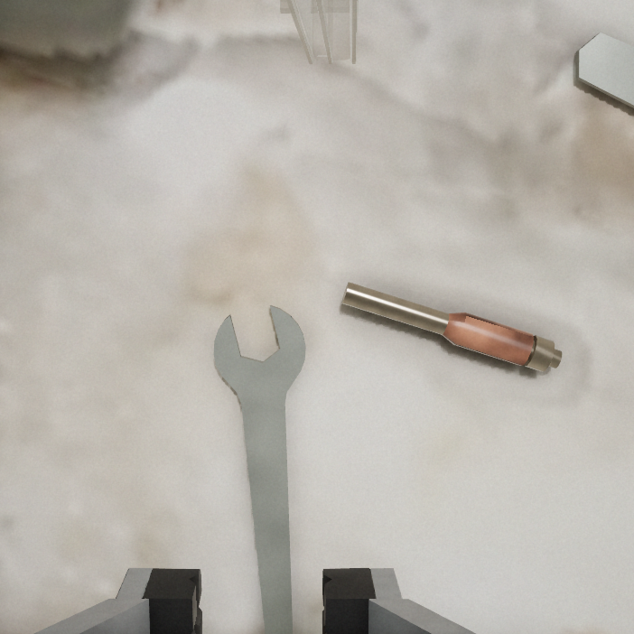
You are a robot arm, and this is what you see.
<question>Taking depth into account, what's the distance between the small grey wrench at <266, 449> and the spot at pixel <116, 598>? Measure in metres. No need to be exact.</question>
<answer>0.09</answer>
<question>Find the distance between the spot at pixel <367, 290> and the camera. Measure in metres. No need to be exact.</question>
<answer>0.25</answer>
<question>How far off is the spot at pixel <116, 598> from whoever took this picture? Measure in metres. No need to be exact.</question>
<answer>0.17</answer>
<question>Which is closer to the camera if you compare the spot at pixel <156, 626> and the spot at pixel <278, 315>?</question>
<answer>spot at pixel <156, 626></answer>
<question>How much is the distance from the spot at pixel <156, 626> to the spot at pixel <249, 386>? Measure in metres. No need to be exact.</question>
<answer>0.09</answer>
<question>distance camera the small grey wrench at <266, 449>
Measure in metres. No need to be exact.</question>
<answer>0.26</answer>
<question>What's the depth of the spot at pixel <253, 507> in this frame? Measure in metres. No need to be exact.</question>
<answer>0.26</answer>
<question>Farther one, the spot at pixel <249, 386> or the spot at pixel <69, 619>?</question>
<answer>spot at pixel <249, 386></answer>
